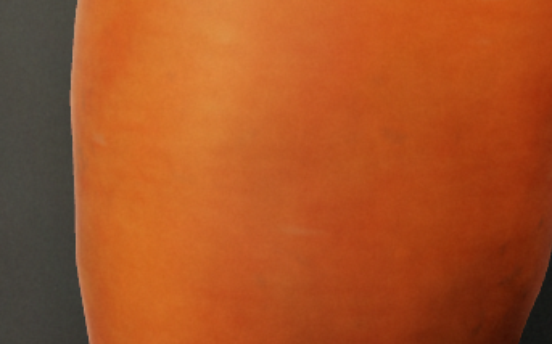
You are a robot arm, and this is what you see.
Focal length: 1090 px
Operator: Depth reading at the spot at pixel (345, 166)?
Robot: 6.3 cm
Operator: Which is nearer to us in this shot, the spot at pixel (7, 320) or the spot at pixel (404, 163)?
Robot: The spot at pixel (404, 163)
Operator: Looking at this photo, what's the depth of the spot at pixel (187, 142)?
Robot: 6.5 cm
Operator: What's the 3D distance the spot at pixel (345, 166) to the spot at pixel (461, 57)?
Robot: 0.9 cm
Operator: What's the depth to the spot at pixel (461, 57)?
Robot: 6.3 cm
Operator: Taking 4 cm as the threshold, is the spot at pixel (95, 68) beyond it from the camera?
Robot: Yes
Operator: In this picture, how far from the camera is the spot at pixel (173, 166)?
Robot: 6.6 cm
